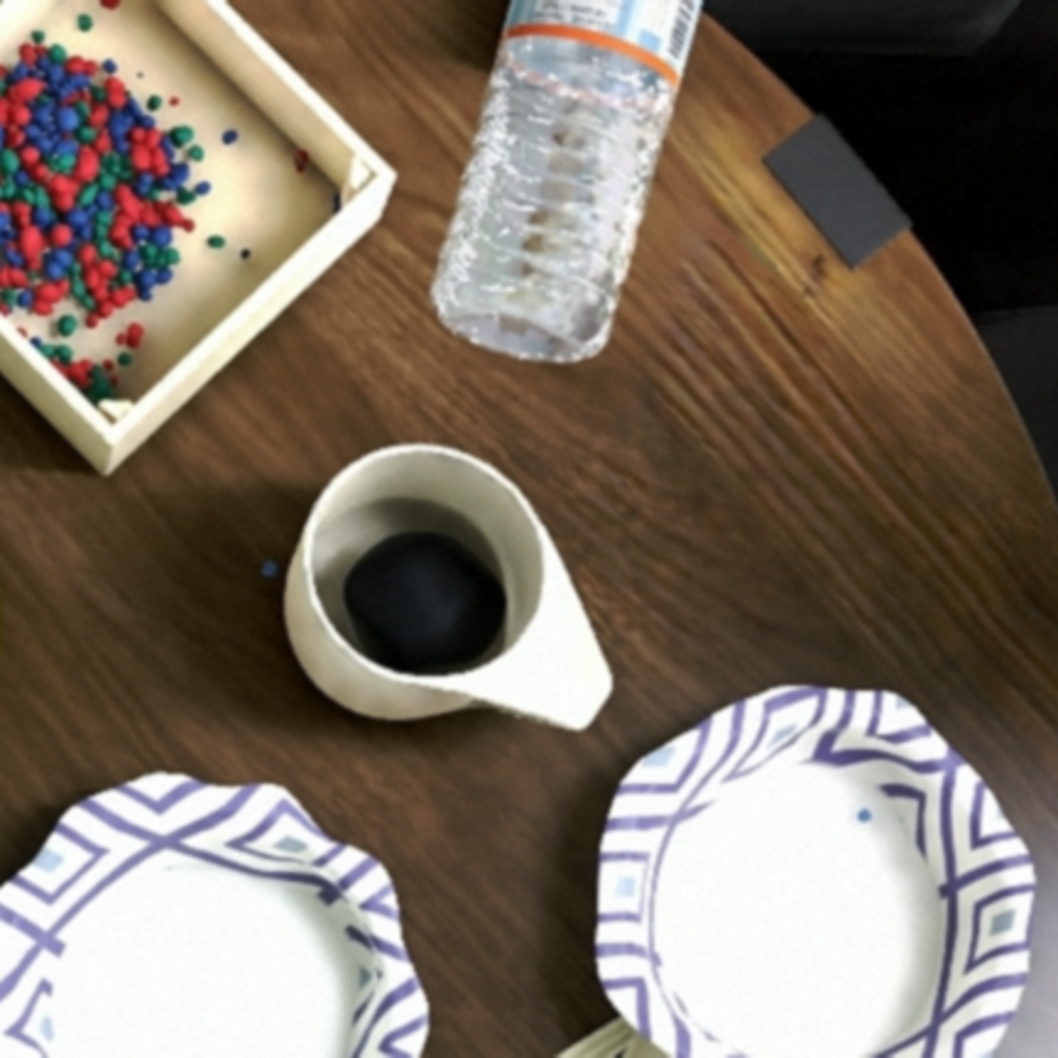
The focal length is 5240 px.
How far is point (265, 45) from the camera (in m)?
1.74
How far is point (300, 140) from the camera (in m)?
1.79
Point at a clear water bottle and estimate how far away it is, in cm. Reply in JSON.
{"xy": [500, 270], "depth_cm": 173.8}
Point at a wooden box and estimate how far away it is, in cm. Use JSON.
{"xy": [260, 182], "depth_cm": 179.0}
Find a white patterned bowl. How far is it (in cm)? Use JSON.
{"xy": [760, 824], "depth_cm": 177.5}
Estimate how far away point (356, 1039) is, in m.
1.74
